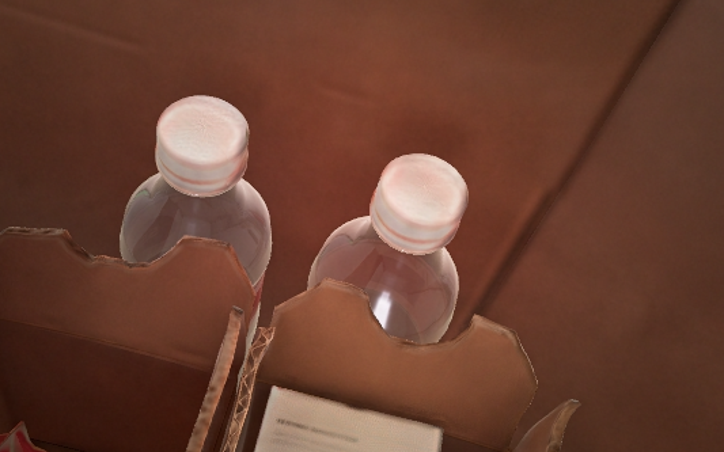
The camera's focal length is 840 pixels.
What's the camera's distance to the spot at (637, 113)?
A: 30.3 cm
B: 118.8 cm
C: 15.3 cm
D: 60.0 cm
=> A
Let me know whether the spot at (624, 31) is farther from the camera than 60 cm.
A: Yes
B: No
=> B
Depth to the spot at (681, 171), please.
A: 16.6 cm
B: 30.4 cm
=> B
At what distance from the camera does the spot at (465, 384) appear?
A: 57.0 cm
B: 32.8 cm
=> B
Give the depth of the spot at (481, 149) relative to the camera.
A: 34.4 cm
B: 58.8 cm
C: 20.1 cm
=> A
